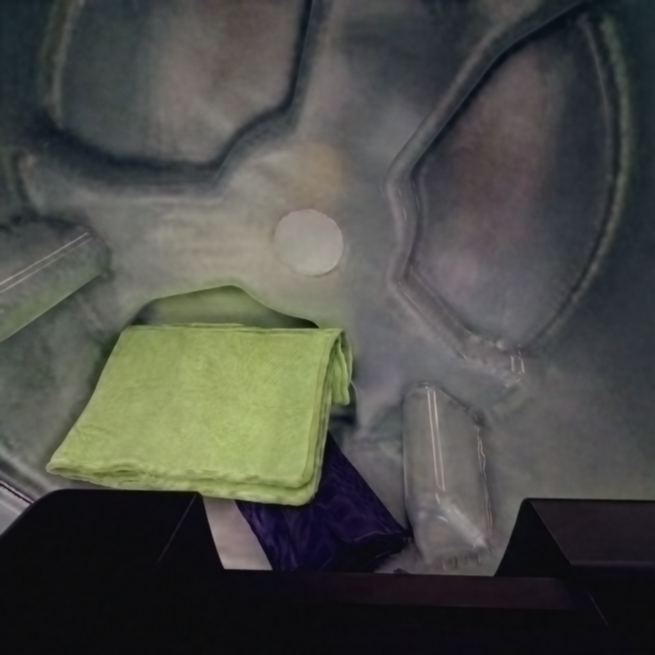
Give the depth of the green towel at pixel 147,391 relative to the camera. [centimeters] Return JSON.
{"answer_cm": 17.7}
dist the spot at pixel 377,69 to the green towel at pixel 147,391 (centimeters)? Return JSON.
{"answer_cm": 14.4}
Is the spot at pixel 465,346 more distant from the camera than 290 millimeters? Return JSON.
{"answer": false}
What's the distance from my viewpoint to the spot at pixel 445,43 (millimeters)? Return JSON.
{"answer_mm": 120}
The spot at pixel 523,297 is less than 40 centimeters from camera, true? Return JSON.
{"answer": true}
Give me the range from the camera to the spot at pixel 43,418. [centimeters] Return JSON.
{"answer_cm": 16.8}
